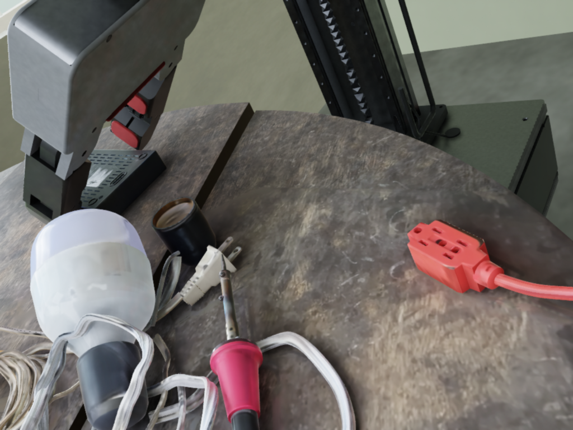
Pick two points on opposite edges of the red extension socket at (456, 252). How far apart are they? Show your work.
Real size ~ 3.5 cm
Endpoints: (442, 283), (466, 231)
Size in pixels = sqrt((466 - 442)**2 + (283 - 231)**2) = 57 px
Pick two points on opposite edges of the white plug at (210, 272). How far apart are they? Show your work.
Real size ~ 2.3 cm
Endpoints: (200, 259), (219, 282)
Size in pixels = sqrt((219 - 200)**2 + (282 - 259)**2) = 30 px
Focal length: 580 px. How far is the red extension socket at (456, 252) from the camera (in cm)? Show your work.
Depth = focal length * real size / size in pixels = 580 * 3.5 / 57 = 35.6 cm
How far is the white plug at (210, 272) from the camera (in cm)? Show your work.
Depth = focal length * real size / size in pixels = 580 * 2.3 / 30 = 44.5 cm
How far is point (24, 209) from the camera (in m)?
0.696
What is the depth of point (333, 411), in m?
0.322
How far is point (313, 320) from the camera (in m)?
0.381
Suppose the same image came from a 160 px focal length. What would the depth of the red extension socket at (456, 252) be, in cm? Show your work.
Depth = focal length * real size / size in pixels = 160 * 3.5 / 57 = 9.8 cm
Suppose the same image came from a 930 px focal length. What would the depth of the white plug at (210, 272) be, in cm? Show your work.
Depth = focal length * real size / size in pixels = 930 * 2.3 / 30 = 71.3 cm
